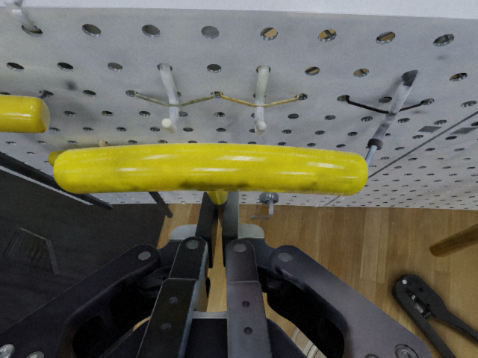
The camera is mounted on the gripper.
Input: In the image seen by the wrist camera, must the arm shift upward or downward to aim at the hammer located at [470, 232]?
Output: Down.
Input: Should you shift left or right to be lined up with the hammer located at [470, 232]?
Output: Right.
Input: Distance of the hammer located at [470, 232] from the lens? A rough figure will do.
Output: 0.36 m.
